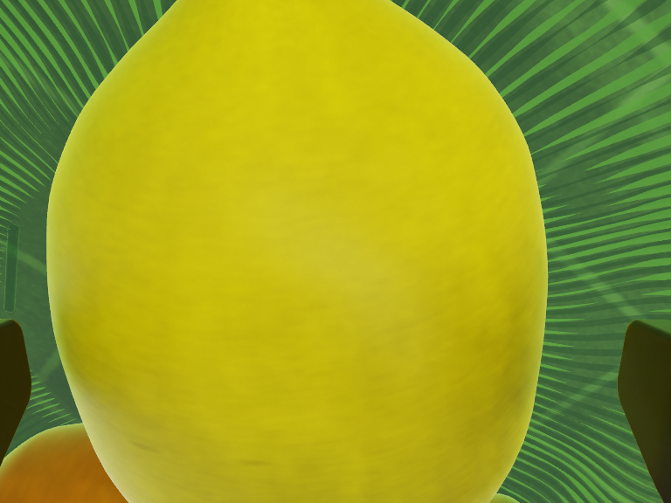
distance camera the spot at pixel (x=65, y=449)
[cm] 15.5 cm
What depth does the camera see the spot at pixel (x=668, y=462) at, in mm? 81 mm
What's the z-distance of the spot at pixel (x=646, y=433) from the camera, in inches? 3.4 in
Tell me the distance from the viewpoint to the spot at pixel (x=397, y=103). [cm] 7.8 cm
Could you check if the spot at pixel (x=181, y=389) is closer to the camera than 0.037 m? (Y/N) N
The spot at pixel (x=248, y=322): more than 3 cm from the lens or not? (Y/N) Y
